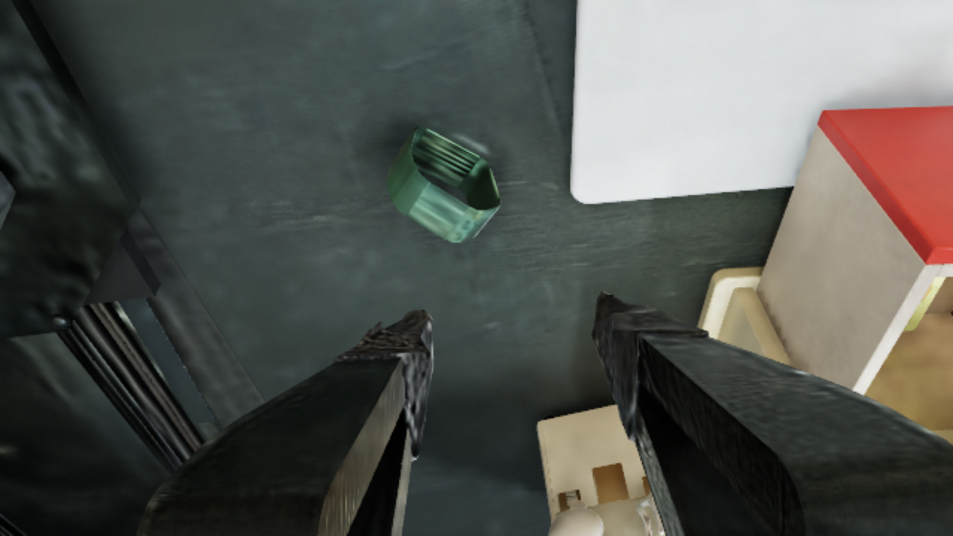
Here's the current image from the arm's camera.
What side-to-side motion aligns the claw with the point at [191, 48] in mm? Write numbers in words. Left: one hundred eleven millimetres.
Which is nearer to the fingertips of the gripper, the point at [332, 39] or the point at [524, 505]? The point at [332, 39].
